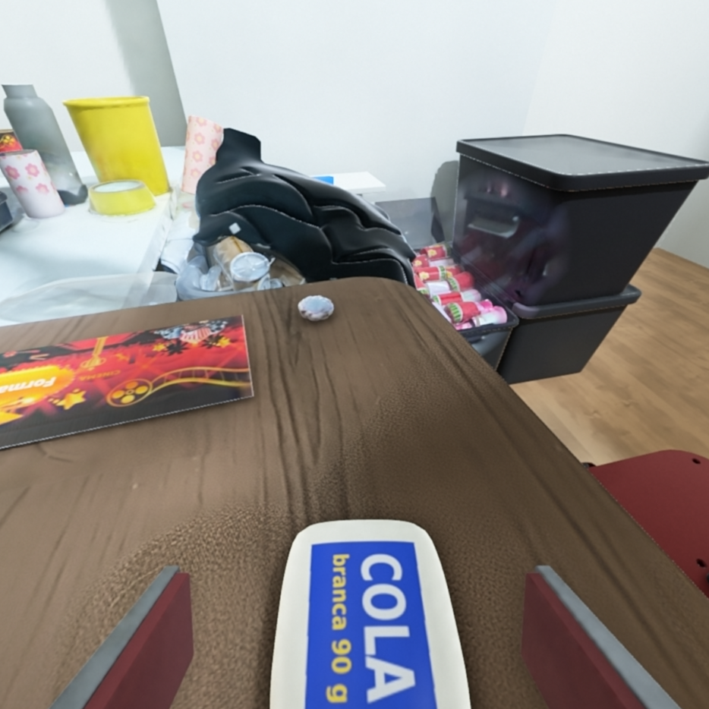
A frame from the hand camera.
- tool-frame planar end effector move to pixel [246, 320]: Left by 0.079 metres, then up by 0.074 metres
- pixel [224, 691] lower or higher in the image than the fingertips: Lower
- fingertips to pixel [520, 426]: 0.138 metres
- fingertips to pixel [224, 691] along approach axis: 0.016 metres
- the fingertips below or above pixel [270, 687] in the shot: Above
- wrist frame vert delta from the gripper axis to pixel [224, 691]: Down by 0.041 metres
